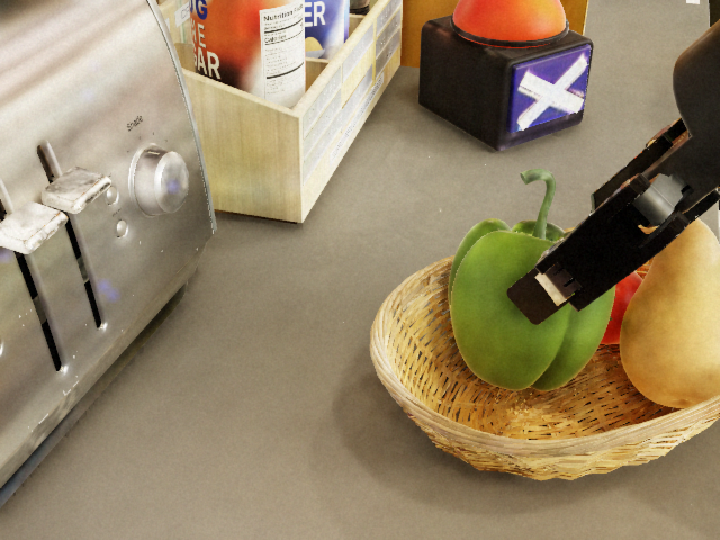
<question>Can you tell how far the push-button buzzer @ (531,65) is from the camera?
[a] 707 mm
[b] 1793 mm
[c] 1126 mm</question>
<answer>a</answer>
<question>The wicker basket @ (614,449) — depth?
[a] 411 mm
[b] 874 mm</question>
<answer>a</answer>
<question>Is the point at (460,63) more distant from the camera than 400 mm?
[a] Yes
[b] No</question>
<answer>a</answer>
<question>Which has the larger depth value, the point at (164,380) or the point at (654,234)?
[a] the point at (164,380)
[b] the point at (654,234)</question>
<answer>a</answer>
